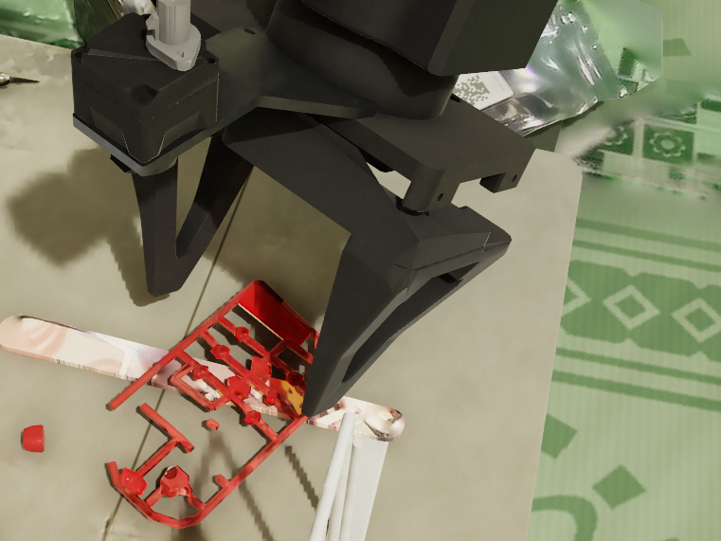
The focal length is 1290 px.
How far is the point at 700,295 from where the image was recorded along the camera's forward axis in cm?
78.7

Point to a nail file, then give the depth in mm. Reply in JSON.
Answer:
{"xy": [95, 345], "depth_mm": 438}

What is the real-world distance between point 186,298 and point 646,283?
0.41m

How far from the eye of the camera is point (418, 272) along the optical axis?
343 millimetres

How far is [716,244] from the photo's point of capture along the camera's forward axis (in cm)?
81.5

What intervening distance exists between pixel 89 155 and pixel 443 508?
200mm

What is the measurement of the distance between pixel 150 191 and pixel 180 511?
3.96 inches

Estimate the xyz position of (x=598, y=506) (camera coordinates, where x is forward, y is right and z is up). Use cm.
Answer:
(68.4, 12.7, -12.6)

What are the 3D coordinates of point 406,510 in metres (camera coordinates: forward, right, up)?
(0.411, 0.015, -0.077)

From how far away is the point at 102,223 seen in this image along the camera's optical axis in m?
0.48

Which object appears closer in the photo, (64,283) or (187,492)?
(187,492)

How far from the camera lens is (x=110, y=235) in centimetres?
47.5

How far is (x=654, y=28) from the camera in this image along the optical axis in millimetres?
815

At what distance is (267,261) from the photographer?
0.47 metres

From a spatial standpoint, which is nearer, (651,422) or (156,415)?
(156,415)

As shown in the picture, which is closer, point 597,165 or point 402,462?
point 402,462

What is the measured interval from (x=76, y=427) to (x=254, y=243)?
3.96 inches

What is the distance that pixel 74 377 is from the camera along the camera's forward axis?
433 mm

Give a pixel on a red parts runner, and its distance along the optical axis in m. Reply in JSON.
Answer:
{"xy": [275, 309], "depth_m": 0.444}
